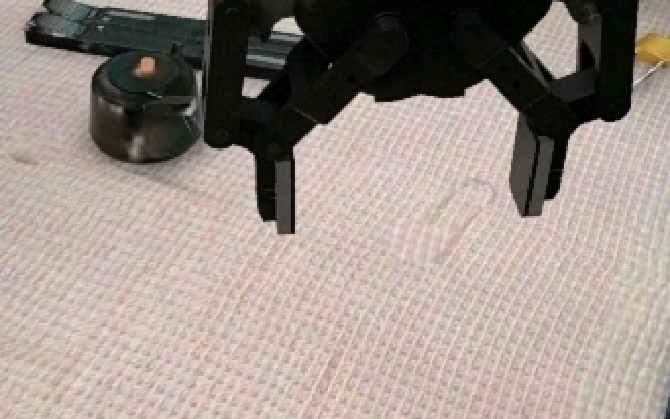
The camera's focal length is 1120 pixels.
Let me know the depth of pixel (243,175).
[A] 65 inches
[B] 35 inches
[B]
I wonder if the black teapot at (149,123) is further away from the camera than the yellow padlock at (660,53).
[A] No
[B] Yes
[A]
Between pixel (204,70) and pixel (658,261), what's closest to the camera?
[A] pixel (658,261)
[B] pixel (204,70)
[B]
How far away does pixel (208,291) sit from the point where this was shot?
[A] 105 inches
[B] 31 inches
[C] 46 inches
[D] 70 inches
[B]
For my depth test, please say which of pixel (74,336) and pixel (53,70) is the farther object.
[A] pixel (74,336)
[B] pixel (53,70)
[B]
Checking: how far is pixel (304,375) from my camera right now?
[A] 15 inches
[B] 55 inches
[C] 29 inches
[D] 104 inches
[C]
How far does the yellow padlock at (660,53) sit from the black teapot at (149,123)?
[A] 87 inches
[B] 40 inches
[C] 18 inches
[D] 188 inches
[C]
